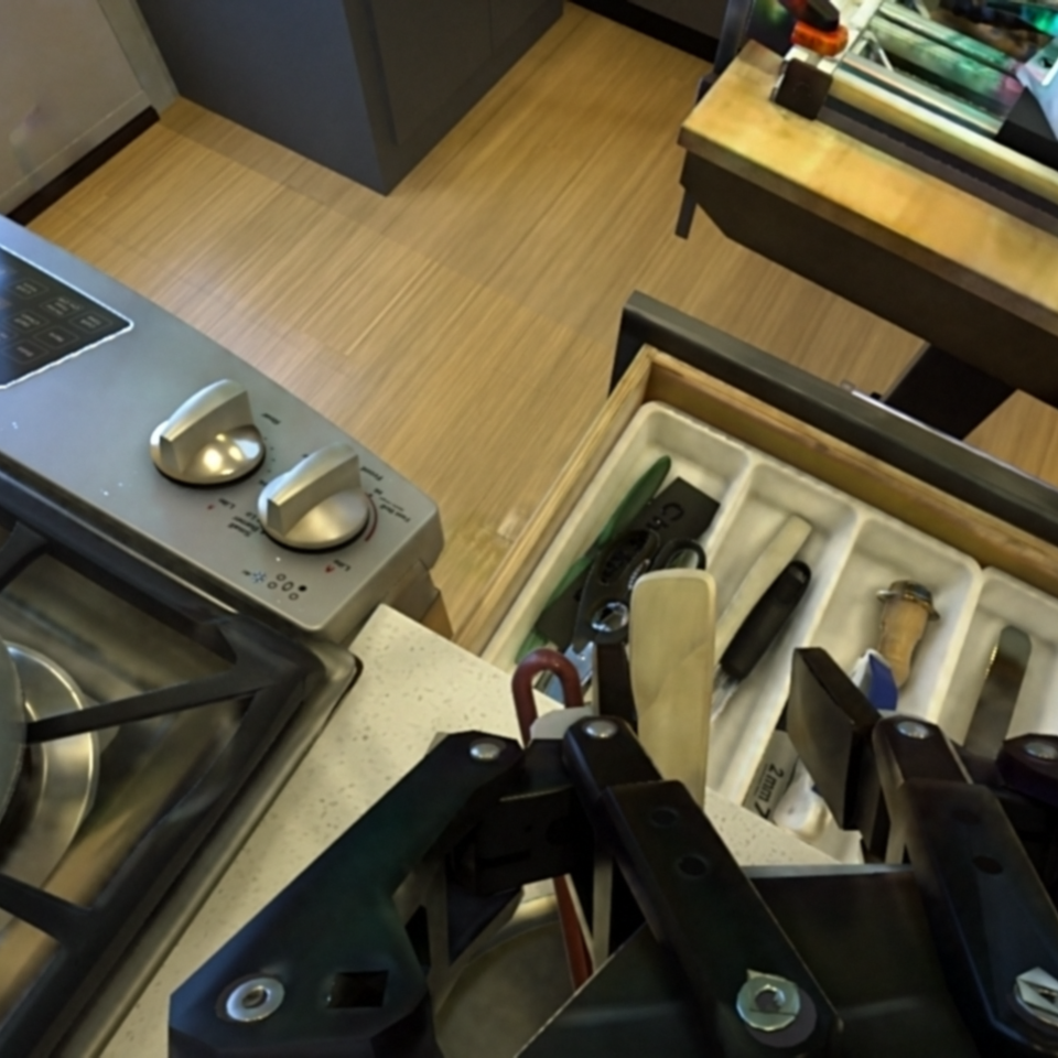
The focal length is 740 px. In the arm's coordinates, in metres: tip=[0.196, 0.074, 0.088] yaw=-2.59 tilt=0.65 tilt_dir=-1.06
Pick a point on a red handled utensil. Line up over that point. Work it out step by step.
Red handled utensil: pixel (525, 671)
Spot straight below the gripper: (664, 720)
Offset right in the image ≈ -0.041 m
Offset up in the image ≈ 0.011 m
Image right, in the arm's axes = (cos(yaw), sin(yaw)) = (cos(-2.59), sin(-2.59)) = (-0.852, -0.524)
Image up, in the arm's axes = (-sin(yaw), cos(yaw)) = (0.524, -0.852)
Move = offset right × image right + offset up × image up = -0.041 × (-0.852, -0.524) + 0.011 × (0.524, -0.852) = (0.041, 0.012) m
Target = tip + move = (0.196, 0.074) + (0.041, 0.012) = (0.237, 0.086) m
Distance to move = √(0.041² + 0.012²) = 0.043 m
Lined up before the move (within 0.02 m)? 0.043 ≥ 0.02, so no
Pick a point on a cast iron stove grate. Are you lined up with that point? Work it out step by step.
Cast iron stove grate: pixel (81, 937)
Spot straight below the gripper: (664, 720)
Offset right in the image ≈ -0.207 m
Offset up in the image ≈ -0.062 m
Image right, in the arm's axes = (cos(yaw), sin(yaw)) = (cos(-2.59), sin(-2.59)) = (-0.852, -0.524)
Image up, in the arm's axes = (-sin(yaw), cos(yaw)) = (0.524, -0.852)
Move = offset right × image right + offset up × image up = -0.207 × (-0.852, -0.524) + (-0.062) × (0.524, -0.852) = (0.144, 0.161) m
Target = tip + move = (0.196, 0.074) + (0.144, 0.161) = (0.340, 0.235) m
Distance to move = √(0.144² + 0.161²) = 0.216 m
Lined up (within 0.02 m)? 0.216 ≥ 0.02, so no
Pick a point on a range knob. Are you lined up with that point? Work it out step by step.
Range knob: pixel (306, 506)
Spot straight below the gripper: (664, 720)
Offset right in the image ≈ -0.152 m
Offset up in the image ≈ 0.123 m
Image right, in the arm's axes = (cos(yaw), sin(yaw)) = (cos(-2.59), sin(-2.59)) = (-0.852, -0.524)
Image up, in the arm's axes = (-sin(yaw), cos(yaw)) = (0.524, -0.852)
Move = offset right × image right + offset up × image up = -0.152 × (-0.852, -0.524) + 0.123 × (0.524, -0.852) = (0.194, -0.025) m
Target = tip + move = (0.196, 0.074) + (0.194, -0.025) = (0.390, 0.049) m
Distance to move = √(0.194² + (-0.025)²) = 0.196 m
Lined up (within 0.02 m)? 0.196 ≥ 0.02, so no
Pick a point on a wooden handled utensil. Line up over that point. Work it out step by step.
Wooden handled utensil: pixel (906, 614)
Spot straight below the gripper: (664, 720)
Offset right in the image ≈ 0.233 m
Offset up in the image ≈ 0.124 m
Image right, in the arm's axes = (cos(yaw), sin(yaw)) = (cos(-2.59), sin(-2.59)) = (-0.852, -0.524)
Image up, in the arm's axes = (-sin(yaw), cos(yaw)) = (0.524, -0.852)
Move = offset right × image right + offset up × image up = 0.233 × (-0.852, -0.524) + 0.124 × (0.524, -0.852) = (-0.134, -0.228) m
Target = tip + move = (0.196, 0.074) + (-0.134, -0.228) = (0.062, -0.154) m
Distance to move = √((-0.134)² + (-0.228)²) = 0.264 m
Lined up before the move (within 0.02 m)? 0.264 ≥ 0.02, so no
